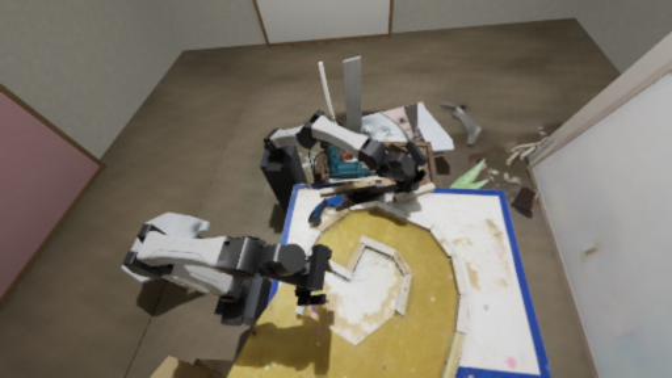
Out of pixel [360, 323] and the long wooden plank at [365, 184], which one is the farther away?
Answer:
the long wooden plank at [365, 184]
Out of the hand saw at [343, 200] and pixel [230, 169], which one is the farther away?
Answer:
pixel [230, 169]
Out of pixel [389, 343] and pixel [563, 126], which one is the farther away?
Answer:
pixel [563, 126]
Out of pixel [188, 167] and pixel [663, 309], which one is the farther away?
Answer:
pixel [188, 167]
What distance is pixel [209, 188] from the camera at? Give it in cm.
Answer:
212.0 centimetres
